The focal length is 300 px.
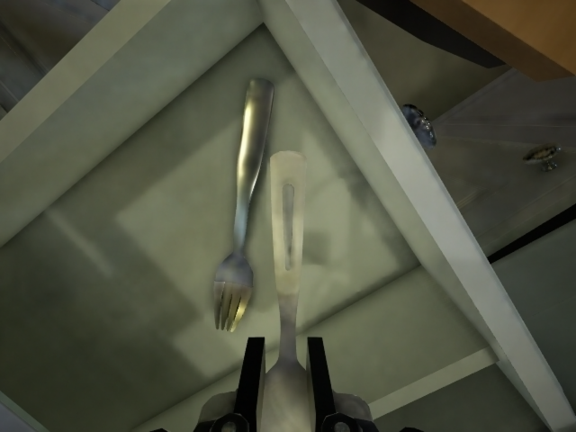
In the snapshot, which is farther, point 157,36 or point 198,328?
point 198,328

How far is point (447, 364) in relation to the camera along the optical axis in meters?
0.17

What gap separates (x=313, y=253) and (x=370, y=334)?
7.5 cm

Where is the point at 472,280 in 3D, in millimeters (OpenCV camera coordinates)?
(74, 26, 120)

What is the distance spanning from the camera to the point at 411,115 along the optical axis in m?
0.16

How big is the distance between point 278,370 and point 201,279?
0.15 m

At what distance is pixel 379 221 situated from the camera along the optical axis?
240 mm

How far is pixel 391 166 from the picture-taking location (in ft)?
0.35

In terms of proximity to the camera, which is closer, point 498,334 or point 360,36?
point 498,334

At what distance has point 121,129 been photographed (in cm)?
20.2

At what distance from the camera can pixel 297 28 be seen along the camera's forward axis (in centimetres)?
10.4

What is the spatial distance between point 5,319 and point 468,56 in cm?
44.9

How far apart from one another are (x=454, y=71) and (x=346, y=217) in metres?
0.86

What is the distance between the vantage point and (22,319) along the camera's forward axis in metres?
0.28

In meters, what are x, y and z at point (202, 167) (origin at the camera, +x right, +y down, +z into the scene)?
(-0.067, -0.037, 0.232)

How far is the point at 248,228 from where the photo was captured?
24.6 cm

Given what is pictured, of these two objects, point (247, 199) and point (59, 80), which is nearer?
point (59, 80)

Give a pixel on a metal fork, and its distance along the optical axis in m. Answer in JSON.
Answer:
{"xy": [229, 271], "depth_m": 0.255}
